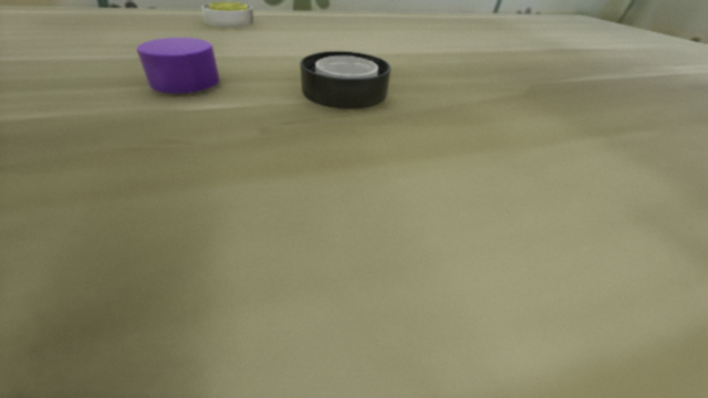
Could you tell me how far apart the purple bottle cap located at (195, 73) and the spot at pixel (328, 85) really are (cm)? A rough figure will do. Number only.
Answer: 6
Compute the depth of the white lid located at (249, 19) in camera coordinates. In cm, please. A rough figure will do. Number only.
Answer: 26
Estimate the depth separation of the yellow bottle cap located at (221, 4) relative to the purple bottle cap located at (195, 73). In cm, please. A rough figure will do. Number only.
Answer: 13
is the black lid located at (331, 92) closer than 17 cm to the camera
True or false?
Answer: true
